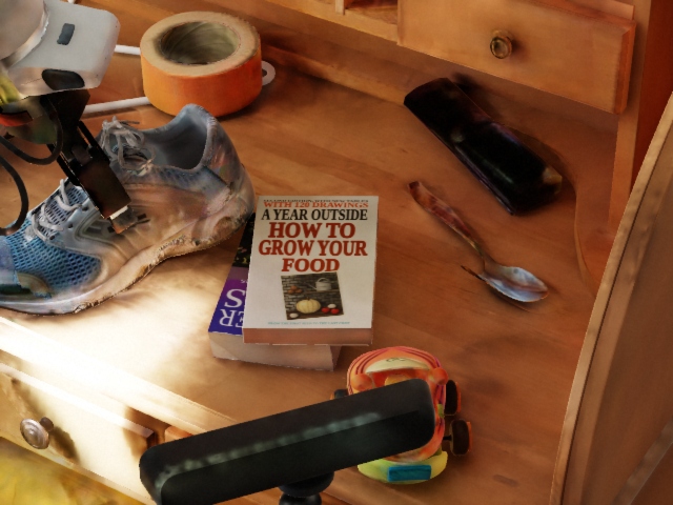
I want to know how far the black case at <488, 149> is from the camera.
a) 6 feet
b) 2 feet
c) 3 feet
d) 11 feet
-> a
How far does the camera sit from the metal spoon at <510, 286>?
a) 3 feet
b) 2 feet
c) 5 feet
-> c
So how far away from us is the white book at <298, 291> in this picture?
a) 5 feet
b) 4 feet
-> a
Estimate the true distance between pixel <116, 52> and the metal spoon at <510, 286>.
a) 2 feet
b) 1 foot
c) 3 feet
-> a
Estimate depth: the orange tape roll at <208, 38>.
a) 4 feet
b) 3 feet
c) 6 feet
d) 10 feet
-> c
